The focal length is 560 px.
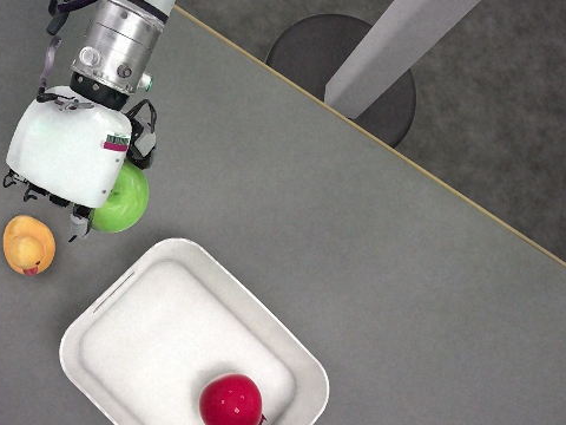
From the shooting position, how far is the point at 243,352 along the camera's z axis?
28.86 inches

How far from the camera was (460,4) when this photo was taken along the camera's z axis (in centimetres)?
103.3

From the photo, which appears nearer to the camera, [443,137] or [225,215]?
[225,215]

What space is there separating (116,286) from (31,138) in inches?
8.79

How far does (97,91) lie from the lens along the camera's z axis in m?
0.452

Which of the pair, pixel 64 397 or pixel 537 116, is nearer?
pixel 64 397

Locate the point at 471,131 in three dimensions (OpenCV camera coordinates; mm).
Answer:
(620, -267, 1894)

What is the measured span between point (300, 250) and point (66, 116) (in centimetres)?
41.5

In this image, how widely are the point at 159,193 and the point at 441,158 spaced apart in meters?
1.287

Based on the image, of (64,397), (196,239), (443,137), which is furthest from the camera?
(443,137)

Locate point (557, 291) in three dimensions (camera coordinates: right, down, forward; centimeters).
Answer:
(42.4, 12.2, 89.7)

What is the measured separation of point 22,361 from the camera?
2.153 feet

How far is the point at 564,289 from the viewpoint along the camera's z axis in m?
0.901

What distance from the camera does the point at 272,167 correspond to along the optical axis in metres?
0.808

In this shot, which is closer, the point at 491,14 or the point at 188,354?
the point at 188,354

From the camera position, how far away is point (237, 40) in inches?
67.92

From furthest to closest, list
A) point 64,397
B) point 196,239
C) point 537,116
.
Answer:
point 537,116 → point 196,239 → point 64,397

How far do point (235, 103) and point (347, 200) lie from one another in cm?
21.7

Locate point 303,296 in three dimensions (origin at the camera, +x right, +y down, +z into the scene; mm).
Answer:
(28, 117, 777)

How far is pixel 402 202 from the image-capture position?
0.855 m

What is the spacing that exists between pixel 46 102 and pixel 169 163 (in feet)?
1.025

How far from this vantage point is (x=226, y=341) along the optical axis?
0.730 meters

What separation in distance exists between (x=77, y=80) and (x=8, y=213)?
316mm
